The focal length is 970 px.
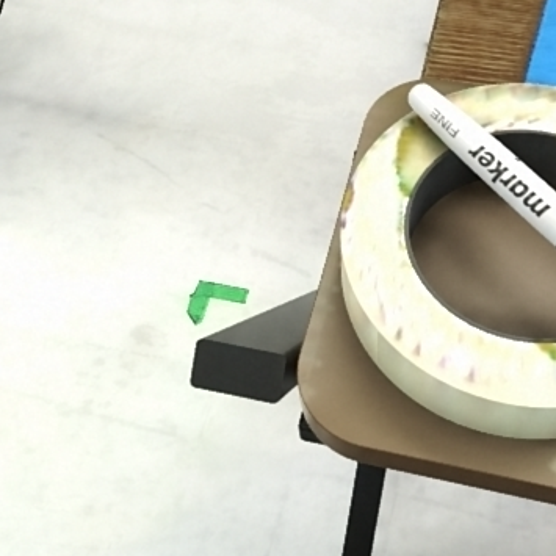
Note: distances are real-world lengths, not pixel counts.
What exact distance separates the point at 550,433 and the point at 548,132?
0.319 ft

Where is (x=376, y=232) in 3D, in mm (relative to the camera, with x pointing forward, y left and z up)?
(295, -30, 14)

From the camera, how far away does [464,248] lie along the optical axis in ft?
1.04

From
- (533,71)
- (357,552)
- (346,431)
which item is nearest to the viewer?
(346,431)

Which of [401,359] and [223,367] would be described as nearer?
[401,359]

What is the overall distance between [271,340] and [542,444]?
0.305 feet

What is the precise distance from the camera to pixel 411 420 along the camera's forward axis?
288 millimetres

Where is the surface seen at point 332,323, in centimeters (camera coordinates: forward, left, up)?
(30.7, -1.7, -1.4)

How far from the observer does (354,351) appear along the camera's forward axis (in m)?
0.30

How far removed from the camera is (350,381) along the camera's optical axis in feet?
0.97

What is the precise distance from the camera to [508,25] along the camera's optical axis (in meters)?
0.54

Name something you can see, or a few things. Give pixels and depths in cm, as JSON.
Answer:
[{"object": "cream masking tape roll", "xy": [494, 362], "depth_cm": 27.0}, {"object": "marker", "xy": [423, 99], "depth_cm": 30.8}]

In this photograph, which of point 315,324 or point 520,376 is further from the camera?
point 315,324

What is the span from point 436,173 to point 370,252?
0.131 ft

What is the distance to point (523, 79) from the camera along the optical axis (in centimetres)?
52.1

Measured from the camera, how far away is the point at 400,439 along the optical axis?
0.29 m

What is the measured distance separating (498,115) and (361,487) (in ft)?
2.32

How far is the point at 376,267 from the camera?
28.9cm
